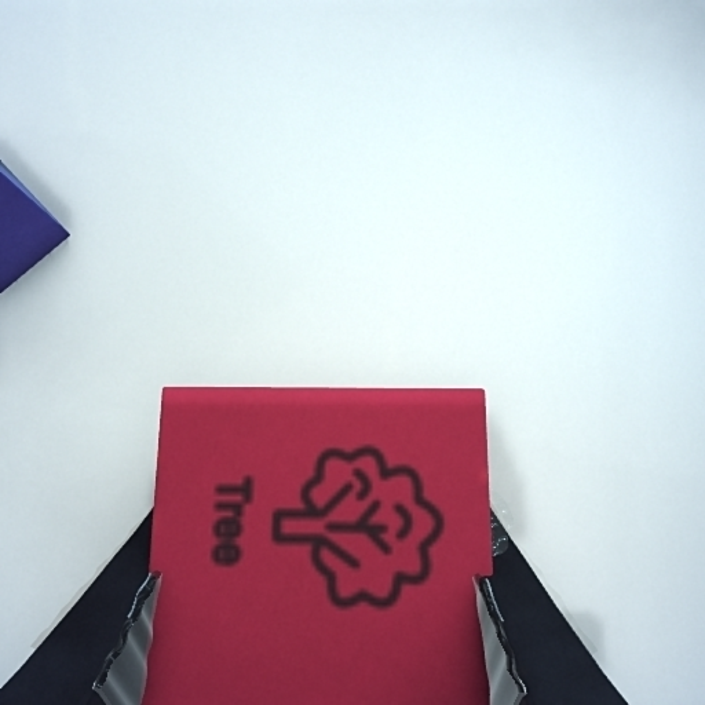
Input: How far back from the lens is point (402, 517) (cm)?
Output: 8.8
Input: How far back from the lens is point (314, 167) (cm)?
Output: 15.9
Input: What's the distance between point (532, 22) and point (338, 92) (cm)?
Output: 5.8
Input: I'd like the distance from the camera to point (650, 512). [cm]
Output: 14.0
